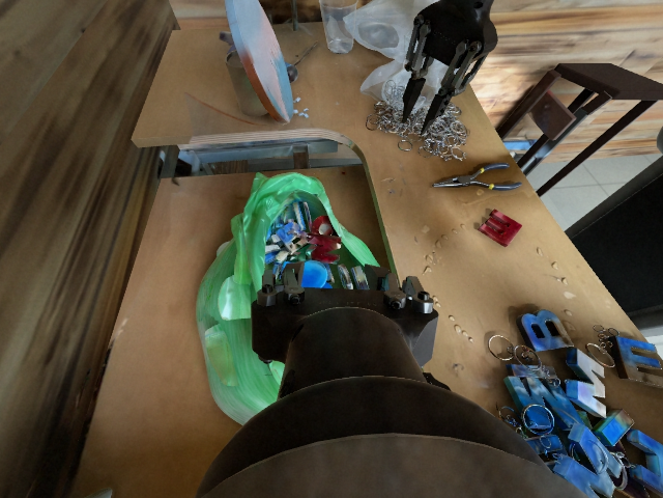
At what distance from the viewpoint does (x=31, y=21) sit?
29.4cm

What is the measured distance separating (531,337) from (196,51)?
2.600 feet

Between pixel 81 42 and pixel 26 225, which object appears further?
pixel 81 42

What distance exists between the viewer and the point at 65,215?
1.000 ft

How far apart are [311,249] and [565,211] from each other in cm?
157.9

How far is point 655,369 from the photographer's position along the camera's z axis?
26.0 cm

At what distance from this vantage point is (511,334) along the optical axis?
0.270 meters

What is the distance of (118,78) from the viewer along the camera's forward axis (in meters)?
0.423

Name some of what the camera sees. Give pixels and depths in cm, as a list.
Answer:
- painted round disc (252, 15): 32.7 cm
- red letter pendant (316, 238): 32.6 cm

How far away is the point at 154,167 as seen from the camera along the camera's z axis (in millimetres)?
505

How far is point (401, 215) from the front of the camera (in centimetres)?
33.9

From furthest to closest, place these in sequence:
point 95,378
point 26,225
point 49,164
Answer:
1. point 95,378
2. point 49,164
3. point 26,225

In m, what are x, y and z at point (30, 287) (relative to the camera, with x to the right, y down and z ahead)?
(-0.342, 0.044, 0.258)

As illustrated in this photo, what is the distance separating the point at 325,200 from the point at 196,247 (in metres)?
0.221

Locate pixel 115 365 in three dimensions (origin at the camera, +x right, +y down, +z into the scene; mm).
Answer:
(-276, 148, 293)

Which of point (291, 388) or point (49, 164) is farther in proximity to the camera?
point (49, 164)

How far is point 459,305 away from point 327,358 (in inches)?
10.44

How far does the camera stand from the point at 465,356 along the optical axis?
10.17 inches
